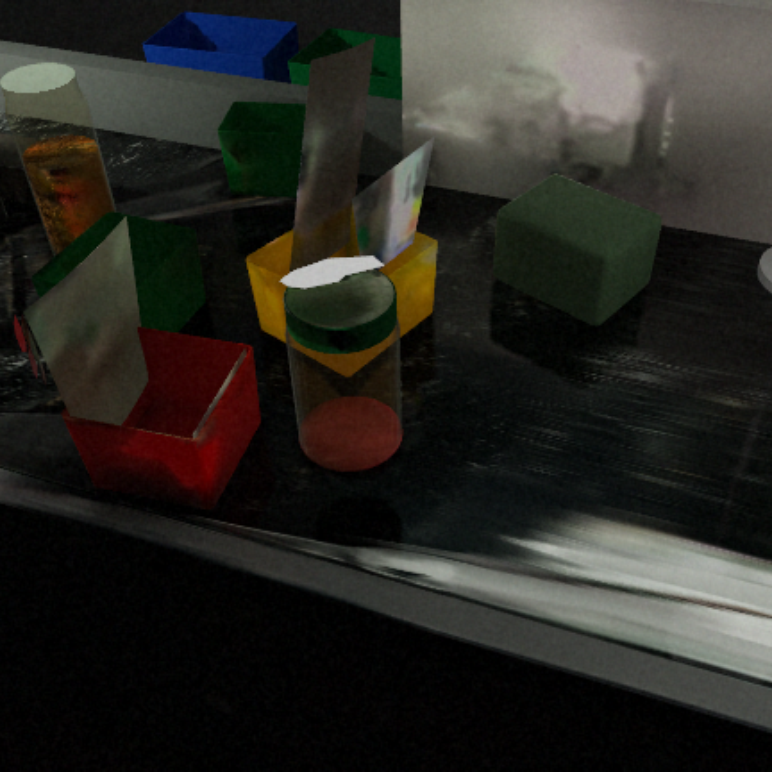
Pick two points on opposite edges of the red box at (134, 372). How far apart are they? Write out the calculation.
Actual size ≈ 20.8 cm
Endpoints: (56, 284), (228, 478)
Size in the image = √((228 - 56)² + (478 - 284)²) = 259 px
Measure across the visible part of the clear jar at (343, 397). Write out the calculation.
Actual size ≈ 9.0 cm
Endpoints: (294, 401), (401, 393)
Size in the image = √((401 - 294)² + (401 - 393)²) = 107 px
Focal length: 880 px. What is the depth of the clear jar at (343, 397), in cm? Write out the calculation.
Depth = focal length × actual size / size in the image = 880 × 9.0 / 107 = 74.0 cm
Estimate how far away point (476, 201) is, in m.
1.104
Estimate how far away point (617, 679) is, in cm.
62.6
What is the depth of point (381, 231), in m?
0.818
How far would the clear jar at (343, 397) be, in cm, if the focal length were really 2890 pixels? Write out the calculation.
Depth = focal length × actual size / size in the image = 2890 × 9.0 / 107 = 243.1 cm
